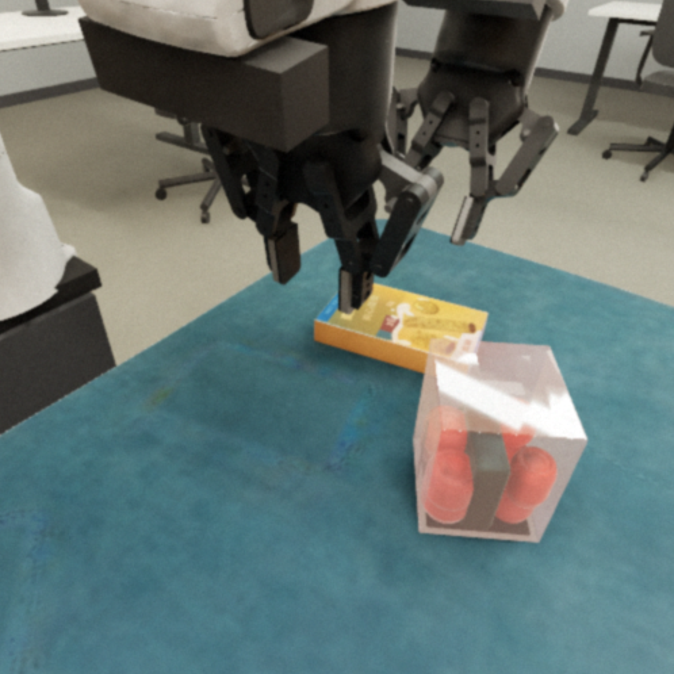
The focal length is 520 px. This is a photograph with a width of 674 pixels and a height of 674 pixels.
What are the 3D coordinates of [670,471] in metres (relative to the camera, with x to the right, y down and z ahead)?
(0.257, 0.103, 0.407)

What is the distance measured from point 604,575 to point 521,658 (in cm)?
8.3

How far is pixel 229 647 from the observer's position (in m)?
0.30

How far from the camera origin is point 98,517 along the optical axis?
36.1 cm

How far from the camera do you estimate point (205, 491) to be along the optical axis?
1.245ft

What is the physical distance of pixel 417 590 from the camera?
32.9 centimetres

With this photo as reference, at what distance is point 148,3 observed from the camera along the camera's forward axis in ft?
0.47

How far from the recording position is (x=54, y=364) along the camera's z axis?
56.7 cm

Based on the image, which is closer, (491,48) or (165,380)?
(491,48)

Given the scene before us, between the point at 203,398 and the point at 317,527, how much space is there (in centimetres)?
15.7

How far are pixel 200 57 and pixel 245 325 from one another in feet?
1.26

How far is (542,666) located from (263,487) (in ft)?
0.67

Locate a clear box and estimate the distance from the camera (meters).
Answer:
(512,408), 0.309 meters

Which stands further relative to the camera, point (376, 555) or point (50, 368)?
point (50, 368)

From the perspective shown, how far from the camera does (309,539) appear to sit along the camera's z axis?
1.160 feet

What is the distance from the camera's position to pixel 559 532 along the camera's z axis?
0.36 m

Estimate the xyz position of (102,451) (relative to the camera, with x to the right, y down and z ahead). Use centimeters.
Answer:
(-18.2, 8.8, 40.5)

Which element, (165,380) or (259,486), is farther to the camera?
(165,380)
